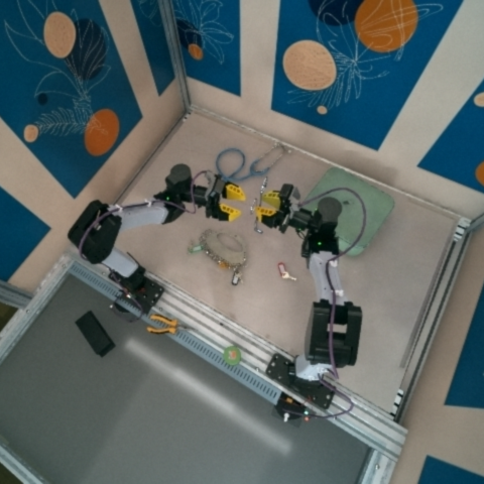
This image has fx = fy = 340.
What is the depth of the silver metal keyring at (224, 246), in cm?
122.9
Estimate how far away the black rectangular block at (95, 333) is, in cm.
111.8
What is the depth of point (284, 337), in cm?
106.4
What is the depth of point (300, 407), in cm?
97.4
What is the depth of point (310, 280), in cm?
112.9
